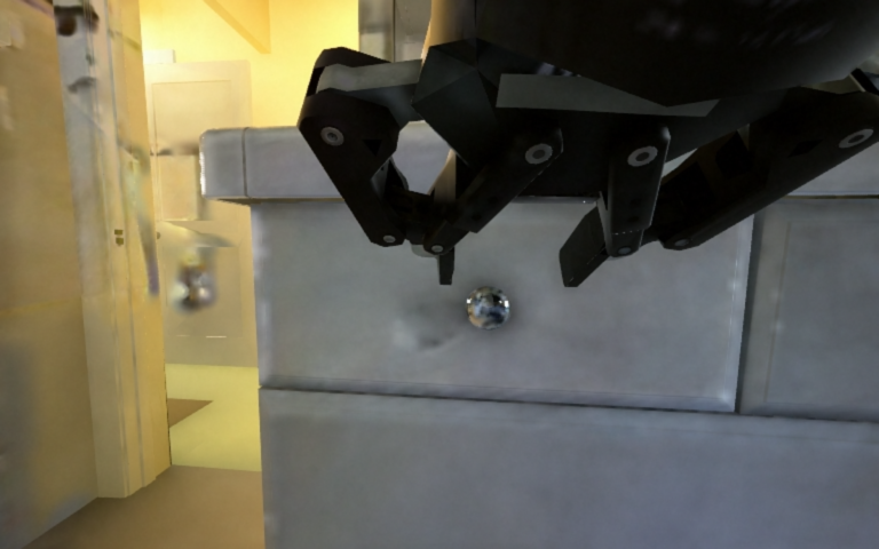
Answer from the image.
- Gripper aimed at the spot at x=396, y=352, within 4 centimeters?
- No.
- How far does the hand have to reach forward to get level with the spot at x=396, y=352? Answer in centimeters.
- For the fingertips to be even with the spot at x=396, y=352, the arm must advance 9.0 centimeters.
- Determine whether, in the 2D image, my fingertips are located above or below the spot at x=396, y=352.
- In the 2D image, the fingertips are above the spot at x=396, y=352.
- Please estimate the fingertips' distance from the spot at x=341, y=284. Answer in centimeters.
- Distance from the claw tips to the spot at x=341, y=284 is estimated at 13.4 centimeters.
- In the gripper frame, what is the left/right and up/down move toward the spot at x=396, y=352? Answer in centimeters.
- To center the spot at x=396, y=352 on the tool axis, the gripper moves 7.1 centimeters to the left and 2.7 centimeters down.
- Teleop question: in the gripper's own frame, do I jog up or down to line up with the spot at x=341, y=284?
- In the gripper's own frame, pointing straight at the spot at x=341, y=284 requires the gripper to move up.
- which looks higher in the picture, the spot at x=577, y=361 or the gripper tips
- In the picture, the gripper tips appear higher than the spot at x=577, y=361.
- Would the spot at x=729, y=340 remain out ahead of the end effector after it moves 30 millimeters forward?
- Yes.
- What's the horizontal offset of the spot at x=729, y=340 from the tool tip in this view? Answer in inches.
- The TCP must translate sideways to align with the spot at x=729, y=340, by 6.7 inches to the right.
